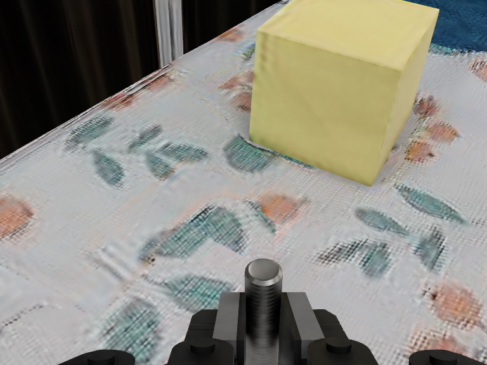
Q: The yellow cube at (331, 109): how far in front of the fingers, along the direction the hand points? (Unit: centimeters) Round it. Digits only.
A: 12
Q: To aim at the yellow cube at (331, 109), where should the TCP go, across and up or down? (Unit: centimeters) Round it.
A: 4 right / 6 up
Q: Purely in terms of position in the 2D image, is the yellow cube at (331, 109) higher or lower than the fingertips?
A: higher
